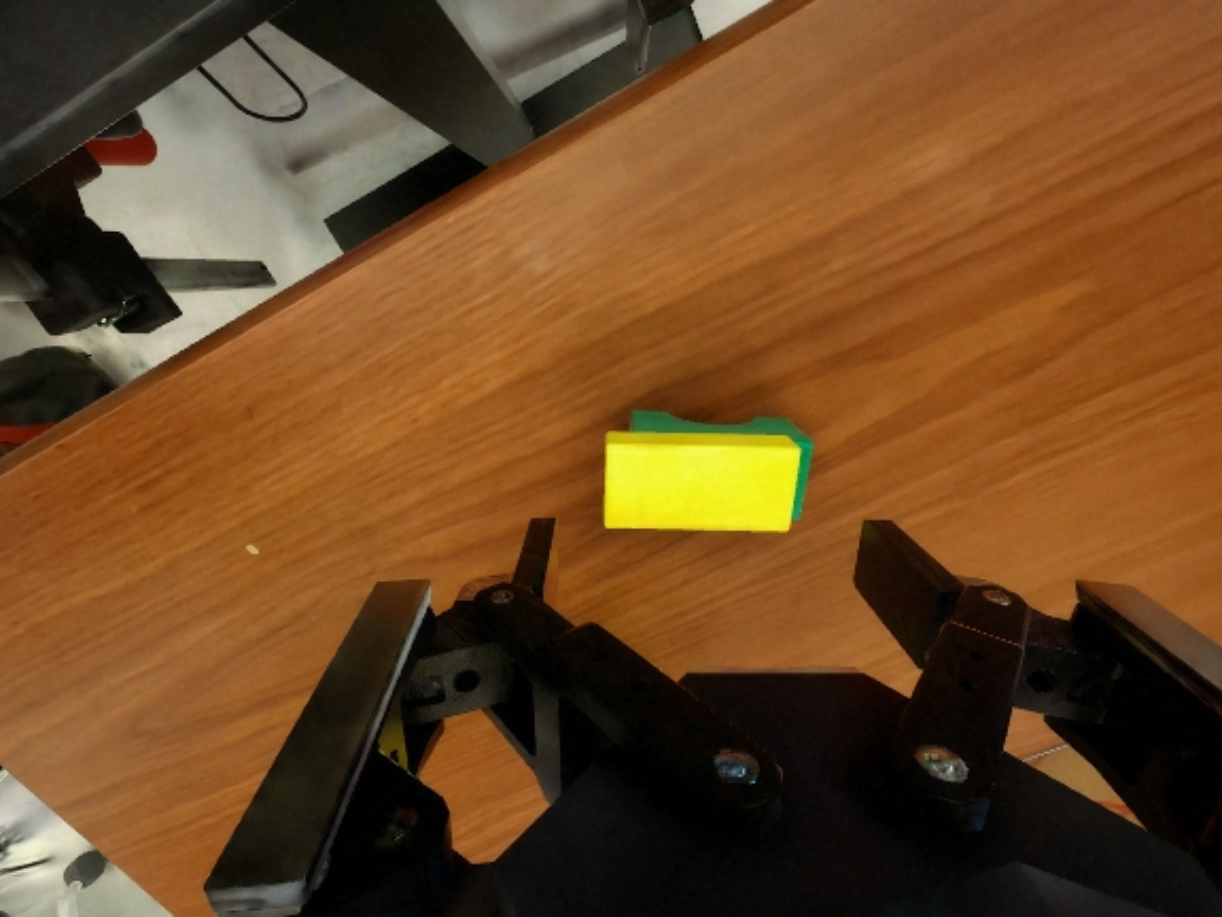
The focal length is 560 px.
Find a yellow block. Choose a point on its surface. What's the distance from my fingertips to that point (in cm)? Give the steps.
Where the fingertips would meet: at (701, 528), depth ≈ 17.1 cm
Yellow block: at (688, 461), depth ≈ 17.5 cm
Ahead = object depth - fingertip depth = 17.5 - 17.1 = 0.4 cm
Right of the fingertips ≈ -0.3 cm
Down from the fingertips ≈ -2.0 cm
Straight-line distance = √(ahead² + right² + down²) = √(0.4² + (-0.3)² + (-2.0)²) = 2.1 cm
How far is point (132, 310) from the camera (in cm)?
25.2
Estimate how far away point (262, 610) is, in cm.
24.6
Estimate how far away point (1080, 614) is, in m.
0.11
